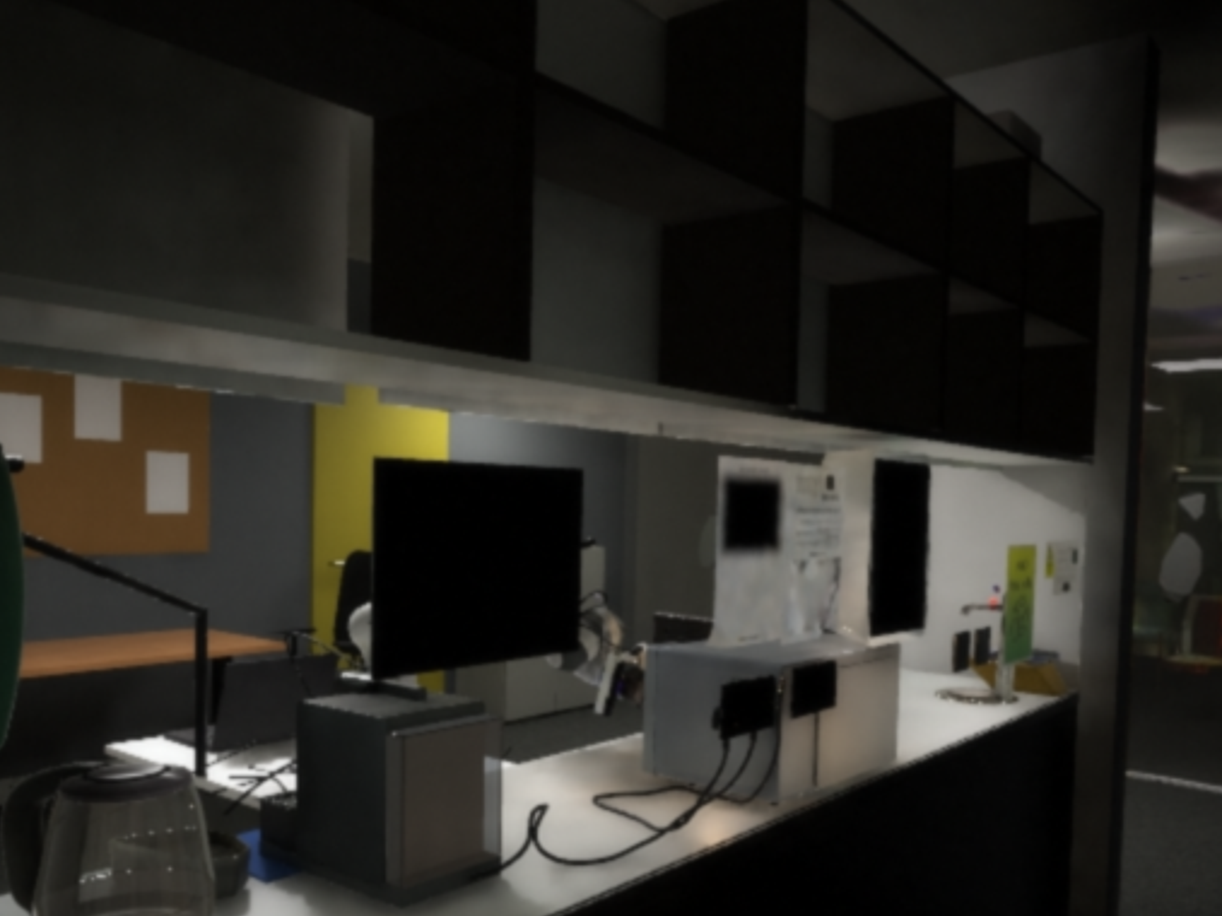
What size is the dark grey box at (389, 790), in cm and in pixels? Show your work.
Real span ≈ 27.7 cm
Edge pixels: (361, 894), (418, 684)
Span in pixels = sqrt((418 - 361)^2 + (894 - 684)^2) = 218 px
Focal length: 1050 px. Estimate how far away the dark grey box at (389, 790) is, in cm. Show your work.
Depth = focal length * real span / span in pixels = 1050 * 27.7 / 218 = 133.4 cm
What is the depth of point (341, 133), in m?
1.411
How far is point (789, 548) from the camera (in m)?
1.728
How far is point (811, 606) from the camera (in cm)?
179.4
